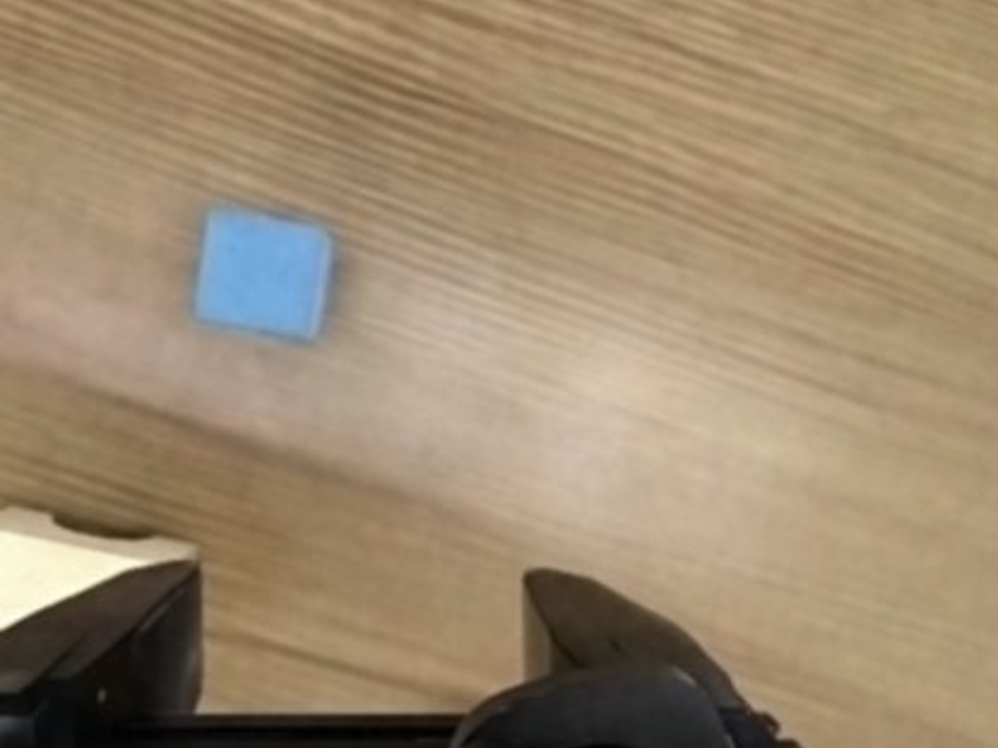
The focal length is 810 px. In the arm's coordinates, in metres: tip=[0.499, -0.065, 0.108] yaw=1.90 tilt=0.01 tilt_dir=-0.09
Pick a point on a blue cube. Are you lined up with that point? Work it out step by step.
Blue cube: pixel (253, 277)
Going straight down, the gripper lands at: (383, 487)
Offset right in the image ≈ -0.031 m
Offset up in the image ≈ 0.063 m
Image right, in the arm's axes = (cos(yaw), sin(yaw)) = (cos(1.90), sin(1.90)) = (-0.323, 0.946)
Image up, in the arm's axes = (-sin(yaw), cos(yaw)) = (-0.946, -0.323)
Move = offset right × image right + offset up × image up = -0.031 × (-0.323, 0.946) + 0.063 × (-0.946, -0.323) = (-0.050, -0.050) m
New position = tip + move = (0.499, -0.065) + (-0.050, -0.050) = (0.449, -0.115) m
Length of the move = √((-0.050)² + (-0.050)²) = 0.071 m
Lined up (within 0.02 m)? 0.071 ≥ 0.02, so no
